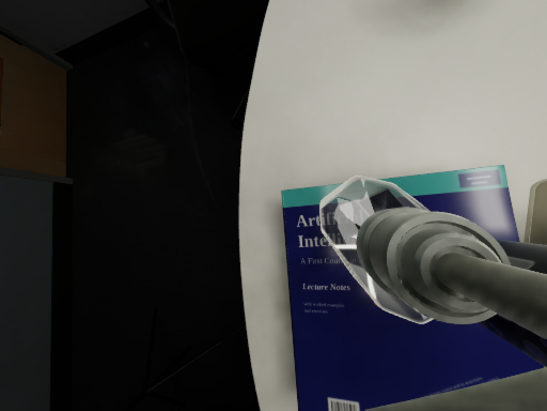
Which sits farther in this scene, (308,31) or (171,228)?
(171,228)

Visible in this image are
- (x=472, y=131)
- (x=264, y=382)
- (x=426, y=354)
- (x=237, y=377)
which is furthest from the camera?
(x=237, y=377)

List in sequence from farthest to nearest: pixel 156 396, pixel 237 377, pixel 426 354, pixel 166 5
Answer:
pixel 166 5 > pixel 237 377 > pixel 156 396 > pixel 426 354

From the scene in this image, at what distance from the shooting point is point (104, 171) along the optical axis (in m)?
1.31

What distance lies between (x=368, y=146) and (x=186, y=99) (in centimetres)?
132.2

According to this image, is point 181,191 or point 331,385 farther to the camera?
point 181,191

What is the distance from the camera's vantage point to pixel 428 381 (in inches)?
5.83

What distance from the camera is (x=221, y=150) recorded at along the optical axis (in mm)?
1077

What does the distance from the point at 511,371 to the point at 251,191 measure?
0.28 meters

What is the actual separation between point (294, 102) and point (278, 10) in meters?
0.14

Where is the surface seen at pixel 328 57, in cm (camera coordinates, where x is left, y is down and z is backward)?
(-7.1, -19.0, -23.2)

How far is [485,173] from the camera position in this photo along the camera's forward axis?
0.485 feet

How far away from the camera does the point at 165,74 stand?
1.23 meters

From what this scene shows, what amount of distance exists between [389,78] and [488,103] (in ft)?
0.33

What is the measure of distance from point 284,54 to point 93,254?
1748mm

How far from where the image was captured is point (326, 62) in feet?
0.76

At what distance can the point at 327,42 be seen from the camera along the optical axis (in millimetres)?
234

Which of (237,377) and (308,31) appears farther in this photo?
(237,377)

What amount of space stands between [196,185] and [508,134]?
116.6cm

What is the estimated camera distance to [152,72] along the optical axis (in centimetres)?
125.7

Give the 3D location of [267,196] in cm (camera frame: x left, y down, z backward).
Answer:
(0.8, -1.2, -24.0)

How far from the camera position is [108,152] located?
131.3cm

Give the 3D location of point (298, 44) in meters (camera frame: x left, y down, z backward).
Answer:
(-0.034, -0.217, -0.243)
